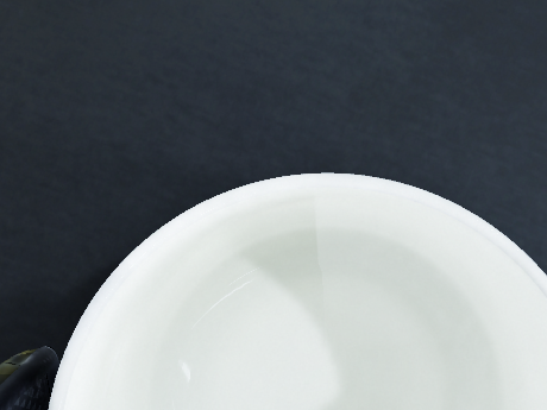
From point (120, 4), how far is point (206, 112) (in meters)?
0.037

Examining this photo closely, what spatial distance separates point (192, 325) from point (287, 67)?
74mm

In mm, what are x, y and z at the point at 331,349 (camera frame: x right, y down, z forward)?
(15, 37, 180)

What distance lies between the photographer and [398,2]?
0.201 m

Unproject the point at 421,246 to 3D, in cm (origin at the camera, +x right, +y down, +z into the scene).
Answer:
(3.5, 1.0, 16.8)

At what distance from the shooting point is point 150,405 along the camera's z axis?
6.75 inches

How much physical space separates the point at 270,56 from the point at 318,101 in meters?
0.018

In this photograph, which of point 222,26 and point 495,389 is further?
point 222,26

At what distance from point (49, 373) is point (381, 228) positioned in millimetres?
84

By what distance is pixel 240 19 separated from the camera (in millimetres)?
203

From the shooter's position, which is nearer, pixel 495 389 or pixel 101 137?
pixel 495 389

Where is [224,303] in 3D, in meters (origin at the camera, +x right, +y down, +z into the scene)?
(-0.012, 0.025, 0.183)

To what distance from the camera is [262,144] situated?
0.648ft

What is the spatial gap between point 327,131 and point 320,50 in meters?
0.022

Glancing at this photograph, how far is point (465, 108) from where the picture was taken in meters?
0.195

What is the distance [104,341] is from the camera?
0.122 meters

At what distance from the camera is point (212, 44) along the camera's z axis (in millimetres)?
202

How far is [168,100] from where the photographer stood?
0.659ft

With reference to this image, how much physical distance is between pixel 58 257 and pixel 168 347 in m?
0.042

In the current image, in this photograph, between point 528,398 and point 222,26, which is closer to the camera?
point 528,398

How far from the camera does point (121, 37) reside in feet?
0.670
